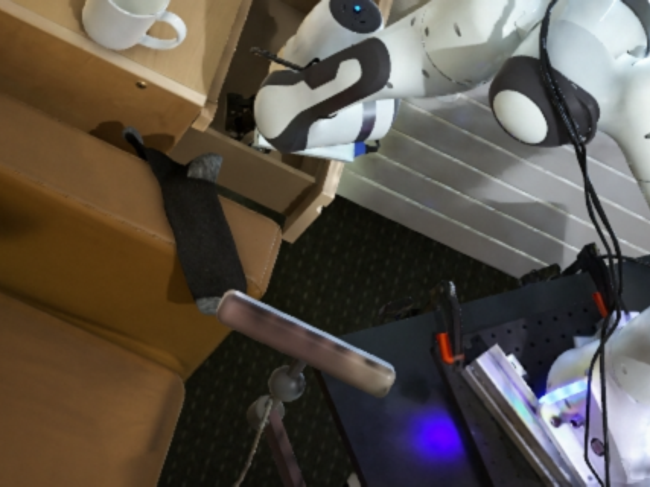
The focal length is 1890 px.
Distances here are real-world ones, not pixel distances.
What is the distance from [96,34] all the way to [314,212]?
1.283ft

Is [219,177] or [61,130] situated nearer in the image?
[61,130]

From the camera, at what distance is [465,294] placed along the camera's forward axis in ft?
10.95

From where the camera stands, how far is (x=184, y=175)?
91.41 inches

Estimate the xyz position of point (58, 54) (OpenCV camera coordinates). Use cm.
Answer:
(-33.2, -23.6, 235.8)

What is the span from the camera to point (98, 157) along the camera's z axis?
2321mm

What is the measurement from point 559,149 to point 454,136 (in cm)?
16.3

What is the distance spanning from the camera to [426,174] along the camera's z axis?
3006mm

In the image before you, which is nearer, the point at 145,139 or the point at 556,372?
the point at 556,372

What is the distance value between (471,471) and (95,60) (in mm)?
687

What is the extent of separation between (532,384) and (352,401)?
250 millimetres

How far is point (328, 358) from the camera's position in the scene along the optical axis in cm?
171.3

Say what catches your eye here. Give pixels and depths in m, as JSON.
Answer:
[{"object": "white mug", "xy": [127, 25], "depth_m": 2.289}, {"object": "black sock", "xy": [200, 216], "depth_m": 2.311}]

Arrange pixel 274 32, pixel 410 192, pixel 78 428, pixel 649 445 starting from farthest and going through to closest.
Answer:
pixel 410 192 > pixel 274 32 > pixel 78 428 > pixel 649 445

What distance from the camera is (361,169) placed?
119.60 inches

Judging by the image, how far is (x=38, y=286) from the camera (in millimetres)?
2468

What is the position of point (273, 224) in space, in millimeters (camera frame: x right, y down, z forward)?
(-65, -24, 2393)

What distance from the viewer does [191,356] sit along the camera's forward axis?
2.52 meters
